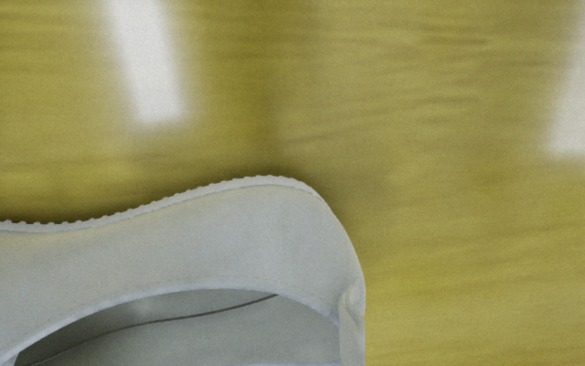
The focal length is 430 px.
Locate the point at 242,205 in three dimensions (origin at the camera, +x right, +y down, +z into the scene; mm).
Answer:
(-18, 8, 153)

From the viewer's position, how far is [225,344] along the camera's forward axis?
0.531 feet

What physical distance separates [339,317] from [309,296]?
1.0 cm

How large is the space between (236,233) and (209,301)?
2.62 inches

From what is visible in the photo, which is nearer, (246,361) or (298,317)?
(246,361)

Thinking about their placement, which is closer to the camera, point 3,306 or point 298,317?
point 3,306

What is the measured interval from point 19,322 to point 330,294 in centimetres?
8.3

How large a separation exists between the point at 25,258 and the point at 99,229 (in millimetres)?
26

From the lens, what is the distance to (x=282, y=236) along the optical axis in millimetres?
140

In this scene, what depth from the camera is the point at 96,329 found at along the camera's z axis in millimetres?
190

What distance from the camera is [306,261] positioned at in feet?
0.442

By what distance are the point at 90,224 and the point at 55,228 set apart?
0.014 metres

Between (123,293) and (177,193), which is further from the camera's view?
(177,193)

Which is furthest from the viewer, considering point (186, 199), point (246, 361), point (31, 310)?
point (186, 199)

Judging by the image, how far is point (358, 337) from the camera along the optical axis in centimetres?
11.4

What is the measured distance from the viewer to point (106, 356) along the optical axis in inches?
7.03

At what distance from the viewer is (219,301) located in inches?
7.60

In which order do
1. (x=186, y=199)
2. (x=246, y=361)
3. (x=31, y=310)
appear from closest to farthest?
(x=31, y=310) < (x=246, y=361) < (x=186, y=199)

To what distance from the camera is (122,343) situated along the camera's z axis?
184mm

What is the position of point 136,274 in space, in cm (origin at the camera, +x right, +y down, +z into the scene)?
(-4.6, 2.7, 12.6)

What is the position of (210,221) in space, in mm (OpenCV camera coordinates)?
(-28, 13, 146)

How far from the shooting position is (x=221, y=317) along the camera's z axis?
0.192 meters
